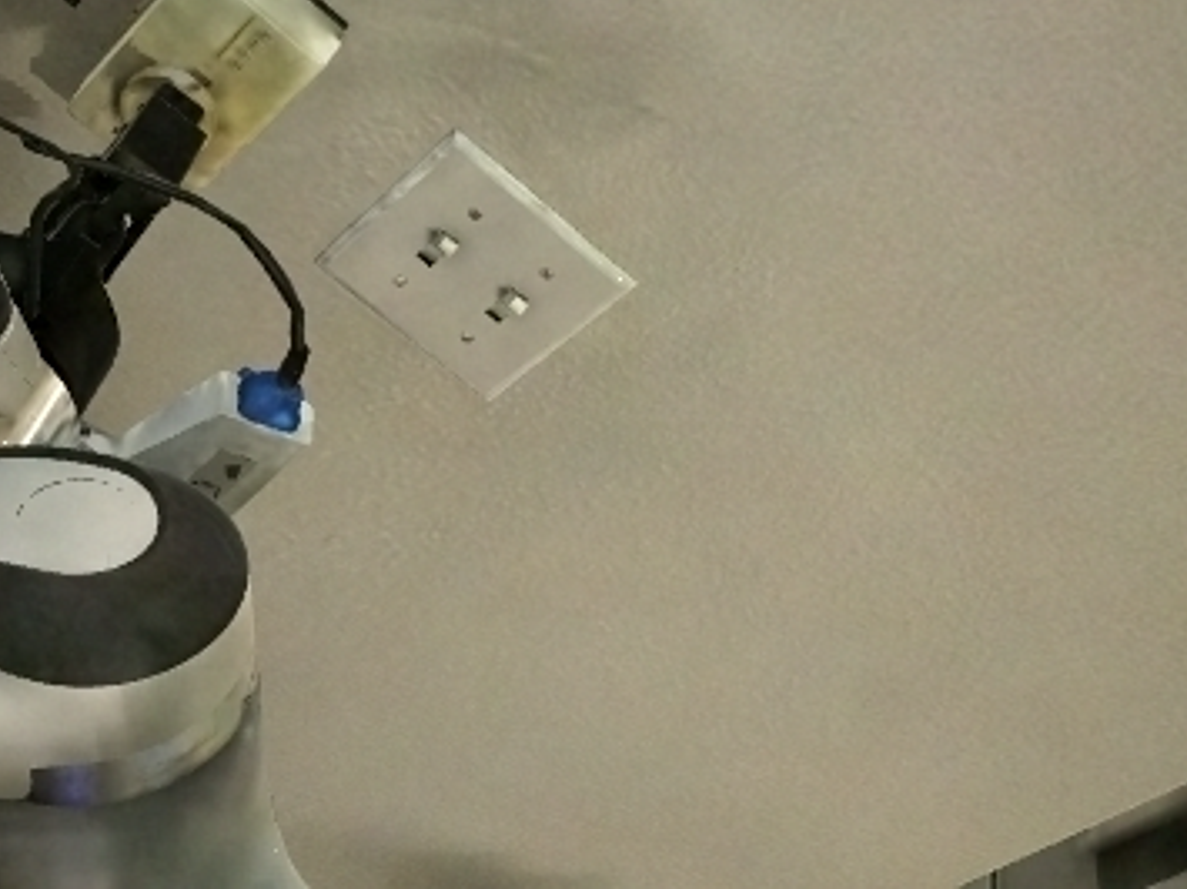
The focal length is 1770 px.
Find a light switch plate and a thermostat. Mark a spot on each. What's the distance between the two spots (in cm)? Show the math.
Light switch plate: at (513, 238), depth: about 85.5 cm
Thermostat: at (249, 68), depth: about 77.9 cm
Gap across the image: about 13.4 cm
Depth gap = 85.5 - 77.9 = 7.6 cm
Distance = sqrt(gap across the image^2 + depth gap^2) = sqrt(13.4^2 + 7.6^2) = 15.4 cm
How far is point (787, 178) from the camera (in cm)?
81.6
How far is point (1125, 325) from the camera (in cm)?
83.3
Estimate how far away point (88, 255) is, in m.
0.659
